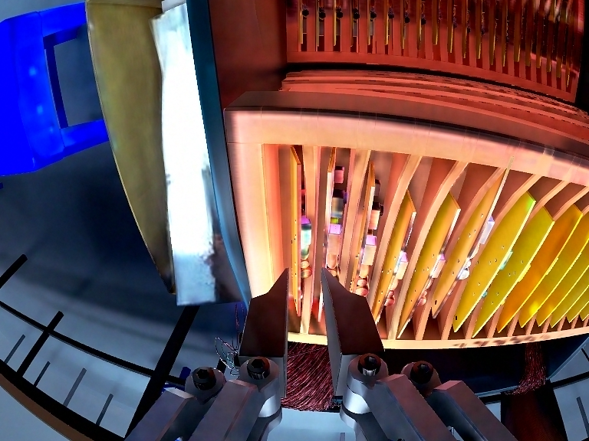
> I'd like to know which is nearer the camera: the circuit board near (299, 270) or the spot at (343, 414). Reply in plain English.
Between the spot at (343, 414) and the circuit board near (299, 270), the nearer to the camera turns out to be the spot at (343, 414).
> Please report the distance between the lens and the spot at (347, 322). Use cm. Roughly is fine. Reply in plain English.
Measured from the camera, the spot at (347, 322) is 8 centimeters away.
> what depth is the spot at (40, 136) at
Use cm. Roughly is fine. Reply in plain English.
The spot at (40, 136) appears at a camera distance of 36 centimeters.
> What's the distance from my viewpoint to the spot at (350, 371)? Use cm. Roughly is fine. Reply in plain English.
The camera sees the spot at (350, 371) at a depth of 6 centimeters.
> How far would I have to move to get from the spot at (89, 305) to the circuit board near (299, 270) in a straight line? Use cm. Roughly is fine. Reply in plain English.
The circuit board near (299, 270) lies at a distance from the spot at (89, 305) of about 194 centimeters.
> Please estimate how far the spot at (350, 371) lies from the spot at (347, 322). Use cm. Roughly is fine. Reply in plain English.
The actual distance between the spot at (350, 371) and the spot at (347, 322) is close to 2 centimeters.
